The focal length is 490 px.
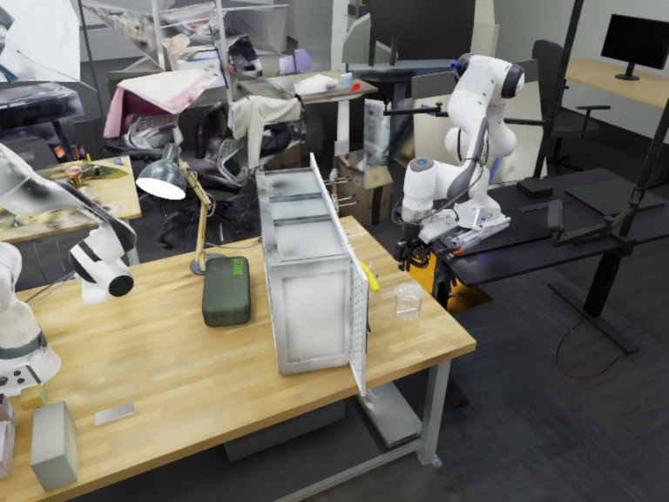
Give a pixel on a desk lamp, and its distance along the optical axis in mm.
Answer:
[171,167], 1547 mm

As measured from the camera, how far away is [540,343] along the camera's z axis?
259.8 centimetres

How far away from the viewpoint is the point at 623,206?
218.9cm

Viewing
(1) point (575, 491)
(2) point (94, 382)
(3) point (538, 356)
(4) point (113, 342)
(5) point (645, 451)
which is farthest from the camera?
(3) point (538, 356)

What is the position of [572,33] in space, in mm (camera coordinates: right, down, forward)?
(980, -894, 2024)

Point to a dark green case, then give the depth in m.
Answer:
(219,303), 1.606 m

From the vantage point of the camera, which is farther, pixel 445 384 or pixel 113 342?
pixel 445 384

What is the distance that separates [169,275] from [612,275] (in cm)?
214.6

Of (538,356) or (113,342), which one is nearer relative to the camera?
(113,342)

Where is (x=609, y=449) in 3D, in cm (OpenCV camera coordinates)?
(115.6, 83.4, 207.0)

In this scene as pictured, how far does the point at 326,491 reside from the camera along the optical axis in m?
1.92

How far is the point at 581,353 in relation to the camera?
253.7 cm

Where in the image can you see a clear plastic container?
[410,308]

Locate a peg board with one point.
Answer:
(309, 235)

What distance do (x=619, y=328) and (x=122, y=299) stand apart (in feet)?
8.25

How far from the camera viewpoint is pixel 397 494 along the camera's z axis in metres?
1.91

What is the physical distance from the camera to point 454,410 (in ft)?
7.36

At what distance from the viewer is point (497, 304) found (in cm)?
287.1

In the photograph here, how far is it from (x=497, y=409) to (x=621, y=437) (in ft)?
1.68

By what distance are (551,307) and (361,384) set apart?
1.86 meters

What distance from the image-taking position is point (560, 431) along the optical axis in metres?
2.14
